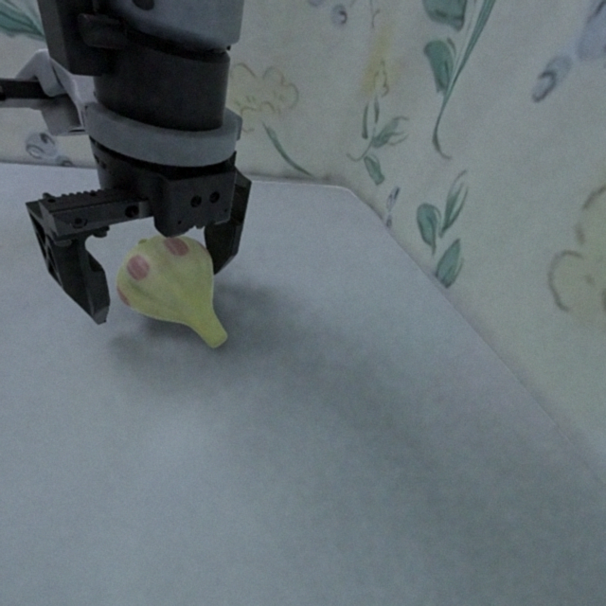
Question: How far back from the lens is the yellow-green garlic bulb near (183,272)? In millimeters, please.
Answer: approximately 178 millimetres

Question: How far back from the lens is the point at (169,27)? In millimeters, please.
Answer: approximately 91 millimetres

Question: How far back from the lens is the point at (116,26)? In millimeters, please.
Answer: approximately 91 millimetres

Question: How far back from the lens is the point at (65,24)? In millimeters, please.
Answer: approximately 88 millimetres

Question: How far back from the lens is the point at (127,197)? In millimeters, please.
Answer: approximately 125 millimetres

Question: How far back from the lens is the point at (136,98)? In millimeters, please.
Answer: approximately 105 millimetres

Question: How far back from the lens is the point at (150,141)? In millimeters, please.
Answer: approximately 110 millimetres

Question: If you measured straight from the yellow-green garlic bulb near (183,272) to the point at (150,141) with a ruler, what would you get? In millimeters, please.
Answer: approximately 81 millimetres

